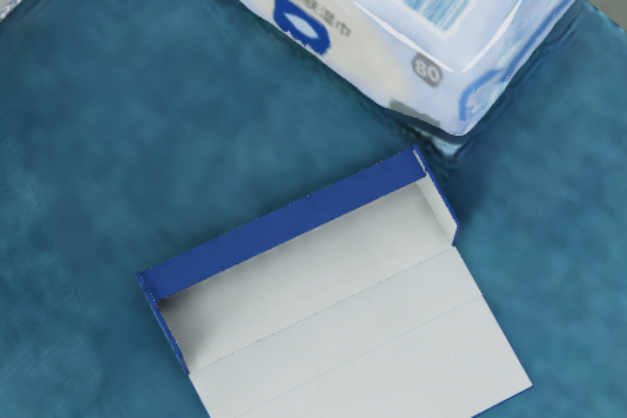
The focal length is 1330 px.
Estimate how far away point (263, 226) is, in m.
0.679
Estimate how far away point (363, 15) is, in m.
0.672
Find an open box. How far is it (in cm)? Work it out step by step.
Location: (382, 294)
Edge pixels: (199, 399), (464, 262)
Size in pixels = √((464 − 199)² + (399 − 262)²) = 298 px
Actual size ≈ 15.9 cm
Depth = focal length × actual size / size in pixels = 1330 × 15.9 / 298 = 71.0 cm
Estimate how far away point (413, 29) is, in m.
0.666
